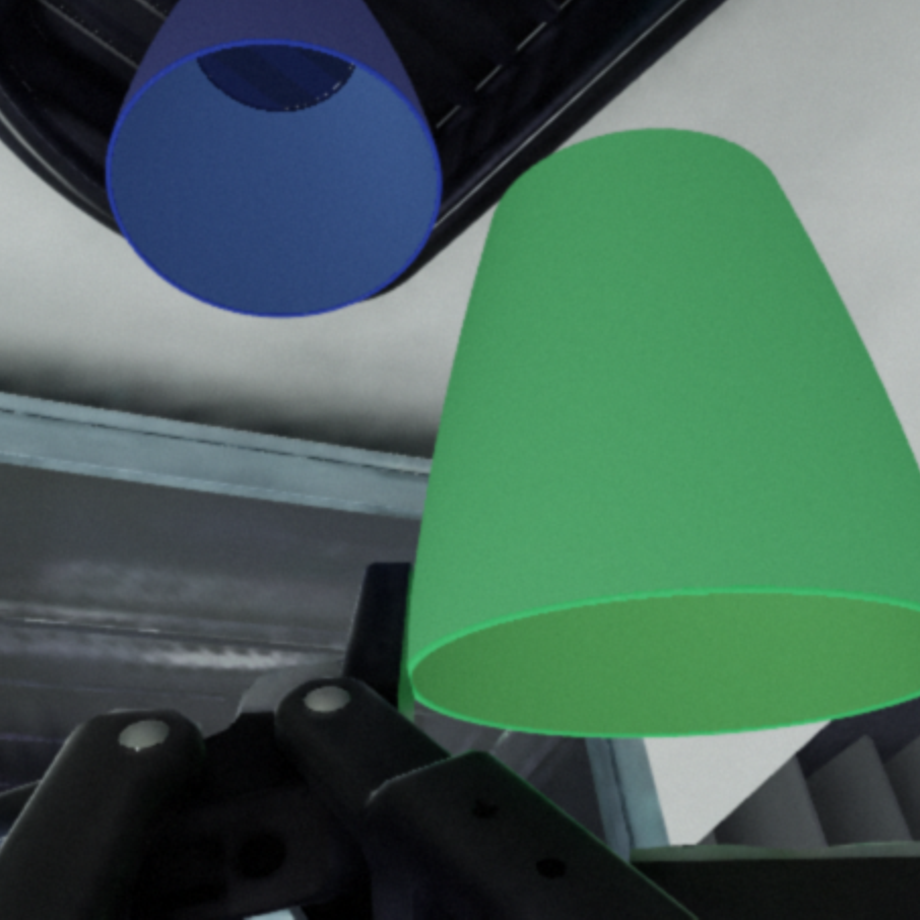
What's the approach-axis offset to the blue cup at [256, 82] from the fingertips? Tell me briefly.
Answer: I'd say 0.17 m.
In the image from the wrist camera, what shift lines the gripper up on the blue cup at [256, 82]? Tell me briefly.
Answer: 0.09 m left and 0.08 m up should do it.
